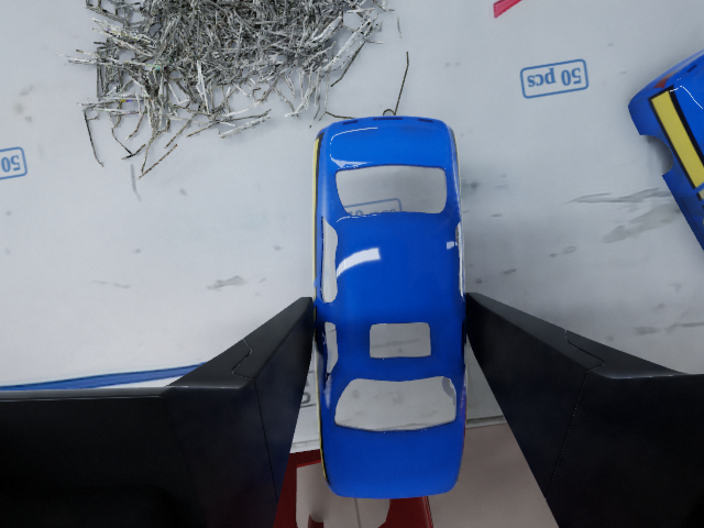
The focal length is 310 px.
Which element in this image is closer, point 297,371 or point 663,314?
point 297,371

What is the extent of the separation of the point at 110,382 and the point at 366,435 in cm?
15.7

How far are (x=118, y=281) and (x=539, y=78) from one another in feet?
0.810

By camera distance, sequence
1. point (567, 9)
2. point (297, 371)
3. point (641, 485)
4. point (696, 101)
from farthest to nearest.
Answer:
point (567, 9)
point (696, 101)
point (297, 371)
point (641, 485)

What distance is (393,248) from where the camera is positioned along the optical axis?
84 mm

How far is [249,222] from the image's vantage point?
0.165m

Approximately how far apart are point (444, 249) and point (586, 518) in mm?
62

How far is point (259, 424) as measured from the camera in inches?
2.39

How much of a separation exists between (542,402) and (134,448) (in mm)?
77

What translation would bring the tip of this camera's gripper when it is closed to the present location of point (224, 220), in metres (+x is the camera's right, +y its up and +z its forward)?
(-0.079, 0.039, 0.054)

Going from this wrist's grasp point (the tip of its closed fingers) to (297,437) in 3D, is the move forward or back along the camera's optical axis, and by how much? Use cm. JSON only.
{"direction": "forward", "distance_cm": 6.2}

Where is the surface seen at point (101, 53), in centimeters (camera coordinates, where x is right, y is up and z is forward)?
(-13.0, 10.9, 16.0)

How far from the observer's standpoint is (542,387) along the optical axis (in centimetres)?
7.0

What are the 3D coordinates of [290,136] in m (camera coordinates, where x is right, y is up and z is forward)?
(-0.032, 0.067, 0.162)

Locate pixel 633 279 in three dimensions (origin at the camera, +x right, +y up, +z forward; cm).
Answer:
(14.9, -0.8, 16.7)

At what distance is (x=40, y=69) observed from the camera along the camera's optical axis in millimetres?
161

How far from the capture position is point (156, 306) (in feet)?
0.550

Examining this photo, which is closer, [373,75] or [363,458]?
[363,458]

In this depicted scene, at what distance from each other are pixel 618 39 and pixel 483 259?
13.2cm

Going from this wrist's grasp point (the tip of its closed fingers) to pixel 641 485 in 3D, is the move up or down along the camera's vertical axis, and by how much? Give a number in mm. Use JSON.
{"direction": "down", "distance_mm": 19}

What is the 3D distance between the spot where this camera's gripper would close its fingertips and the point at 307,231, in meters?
0.073

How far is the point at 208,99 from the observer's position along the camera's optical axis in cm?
16.1

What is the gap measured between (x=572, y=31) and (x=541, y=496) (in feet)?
3.912

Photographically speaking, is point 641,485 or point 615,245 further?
point 615,245

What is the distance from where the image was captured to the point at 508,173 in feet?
0.539

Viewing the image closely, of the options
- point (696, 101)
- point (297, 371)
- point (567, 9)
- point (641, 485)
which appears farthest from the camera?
point (567, 9)

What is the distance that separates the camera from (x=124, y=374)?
17.1 cm
